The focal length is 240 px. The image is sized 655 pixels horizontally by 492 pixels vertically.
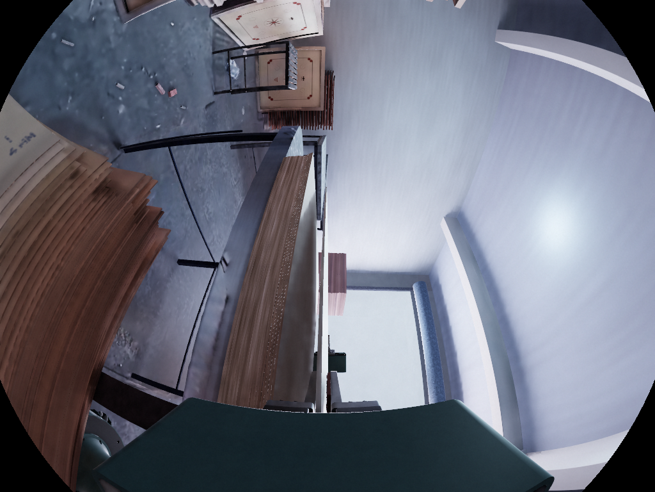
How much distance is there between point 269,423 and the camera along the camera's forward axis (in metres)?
0.086

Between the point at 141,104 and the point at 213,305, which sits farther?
the point at 141,104

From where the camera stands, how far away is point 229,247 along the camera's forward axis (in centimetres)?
38.4

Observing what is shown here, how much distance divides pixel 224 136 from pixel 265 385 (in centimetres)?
80.5

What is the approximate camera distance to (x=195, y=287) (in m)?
1.588

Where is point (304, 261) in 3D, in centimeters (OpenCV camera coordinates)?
(-4.3, 2.9, 46.1)

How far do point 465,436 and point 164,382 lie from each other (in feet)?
5.431

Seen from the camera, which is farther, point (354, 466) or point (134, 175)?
point (134, 175)

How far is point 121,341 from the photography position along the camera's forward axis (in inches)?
31.76

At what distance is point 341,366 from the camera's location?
88.6 cm

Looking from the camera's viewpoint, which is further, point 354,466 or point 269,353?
point 269,353

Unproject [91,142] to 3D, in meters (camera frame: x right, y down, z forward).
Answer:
(-0.950, -0.416, 0.587)

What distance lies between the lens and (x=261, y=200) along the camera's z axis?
0.461 metres

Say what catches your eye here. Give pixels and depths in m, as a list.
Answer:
- plywood sheet (270, 341): 0.262 m
- brown panel (52, 247): 0.198 m
- pale top panel (319, 387): 0.137 m

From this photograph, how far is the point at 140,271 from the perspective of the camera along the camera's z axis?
380 millimetres

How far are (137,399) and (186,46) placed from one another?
1800 mm

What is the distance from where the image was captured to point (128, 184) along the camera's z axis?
0.363 meters

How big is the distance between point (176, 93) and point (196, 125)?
347 mm
